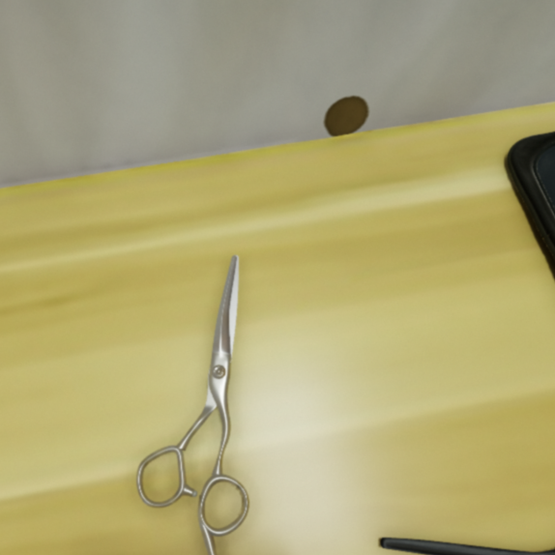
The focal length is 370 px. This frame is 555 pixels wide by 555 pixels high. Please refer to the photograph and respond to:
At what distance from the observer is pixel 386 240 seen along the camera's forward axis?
0.249 meters

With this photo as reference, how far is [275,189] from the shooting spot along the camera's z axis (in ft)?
0.861

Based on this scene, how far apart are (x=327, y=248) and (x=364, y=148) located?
0.089 m

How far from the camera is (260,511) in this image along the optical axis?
161mm

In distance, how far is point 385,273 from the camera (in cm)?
23.7

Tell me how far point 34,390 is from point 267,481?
13.2 centimetres

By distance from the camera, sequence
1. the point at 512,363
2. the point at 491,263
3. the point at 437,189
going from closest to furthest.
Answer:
1. the point at 512,363
2. the point at 491,263
3. the point at 437,189

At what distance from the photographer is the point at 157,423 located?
6.95 inches

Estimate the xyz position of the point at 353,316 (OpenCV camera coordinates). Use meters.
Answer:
(0.042, 0.025, 0.219)

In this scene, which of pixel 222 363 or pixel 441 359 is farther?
pixel 441 359

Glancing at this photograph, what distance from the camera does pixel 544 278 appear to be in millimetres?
245

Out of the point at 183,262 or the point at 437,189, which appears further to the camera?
the point at 437,189

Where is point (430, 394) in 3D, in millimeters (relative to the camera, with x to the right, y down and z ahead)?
(81, 65, 200)

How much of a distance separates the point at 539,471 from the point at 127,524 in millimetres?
203

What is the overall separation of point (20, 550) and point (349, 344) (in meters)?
0.192

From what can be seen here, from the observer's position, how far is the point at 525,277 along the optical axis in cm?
24.4

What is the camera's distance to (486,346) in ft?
0.715
